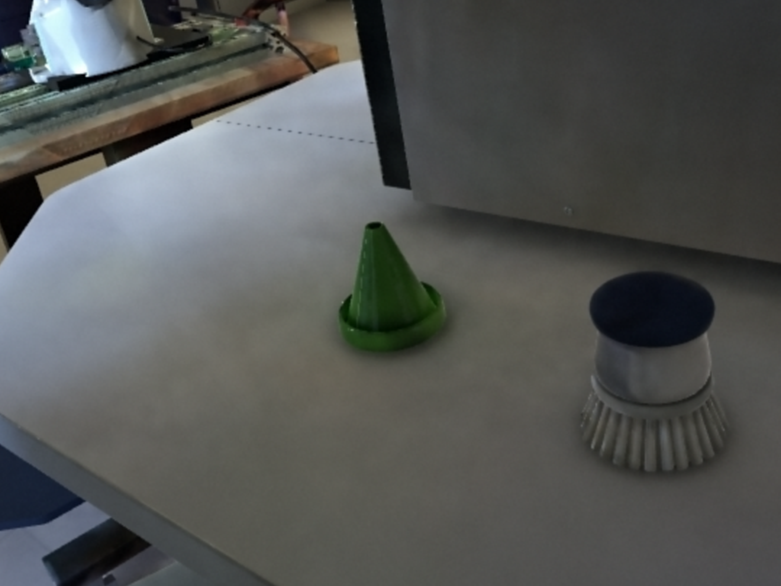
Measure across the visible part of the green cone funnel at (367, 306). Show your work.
True size ≈ 6.0 cm
Opposite edges: (339, 329), (412, 270)
Size in the image = √((412 - 339)² + (329 - 270)²) = 94 px
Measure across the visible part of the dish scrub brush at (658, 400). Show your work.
True size ≈ 6.1 cm
Opposite edges: (588, 399), (718, 402)
Size in the image = √((718 - 588)² + (402 - 399)²) = 130 px
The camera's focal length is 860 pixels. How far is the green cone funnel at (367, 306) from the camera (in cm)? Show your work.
Depth = focal length · true size / size in the image = 860 · 6.0 / 94 = 54.9 cm
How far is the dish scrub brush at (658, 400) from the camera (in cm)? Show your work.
Depth = focal length · true size / size in the image = 860 · 6.1 / 130 = 40.4 cm
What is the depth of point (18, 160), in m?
1.022
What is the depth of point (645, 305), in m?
0.390
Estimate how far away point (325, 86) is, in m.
1.097
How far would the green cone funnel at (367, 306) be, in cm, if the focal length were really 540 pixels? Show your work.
Depth = focal length · true size / size in the image = 540 · 6.0 / 94 = 34.5 cm
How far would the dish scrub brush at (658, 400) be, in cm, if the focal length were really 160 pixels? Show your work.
Depth = focal length · true size / size in the image = 160 · 6.1 / 130 = 7.5 cm
